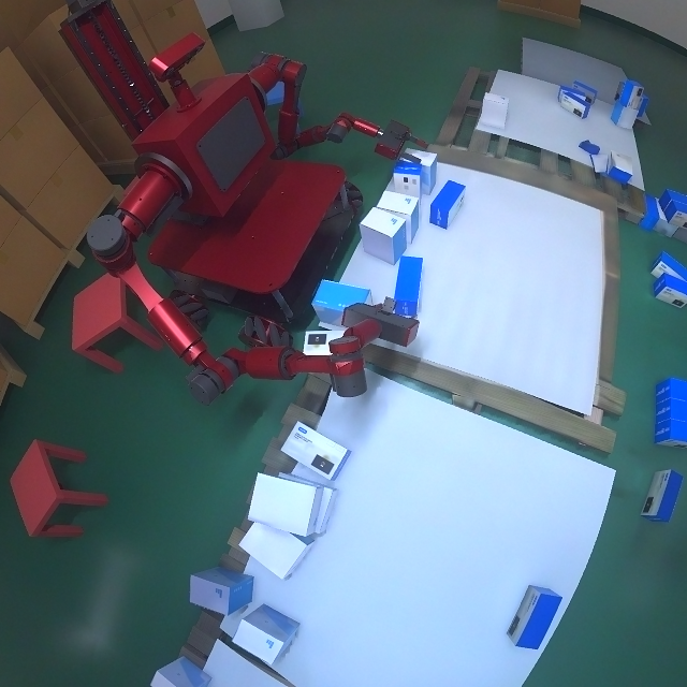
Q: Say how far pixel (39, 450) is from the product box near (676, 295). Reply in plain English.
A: Around 257.8 centimetres, point to point.
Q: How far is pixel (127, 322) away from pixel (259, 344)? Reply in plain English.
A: Best guess: 52.6 centimetres.
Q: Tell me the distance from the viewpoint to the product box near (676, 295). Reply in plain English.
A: The camera is 96.5 centimetres from the product box near (676, 295).
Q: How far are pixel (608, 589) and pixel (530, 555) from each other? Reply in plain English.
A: ~40.6 centimetres
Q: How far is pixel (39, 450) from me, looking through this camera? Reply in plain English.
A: Approximately 91.8 centimetres.
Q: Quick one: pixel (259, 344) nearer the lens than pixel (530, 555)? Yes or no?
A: No
